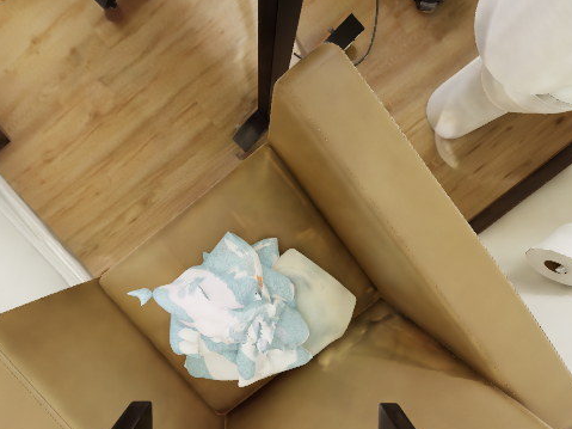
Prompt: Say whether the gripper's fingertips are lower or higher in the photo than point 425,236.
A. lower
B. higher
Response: A

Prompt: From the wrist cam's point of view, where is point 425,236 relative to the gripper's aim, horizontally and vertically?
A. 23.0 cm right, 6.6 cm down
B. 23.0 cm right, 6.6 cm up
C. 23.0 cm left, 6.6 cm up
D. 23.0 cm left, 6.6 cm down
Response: B

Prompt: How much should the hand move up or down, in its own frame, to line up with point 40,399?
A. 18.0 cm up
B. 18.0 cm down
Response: B

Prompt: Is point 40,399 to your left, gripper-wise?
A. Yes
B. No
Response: A

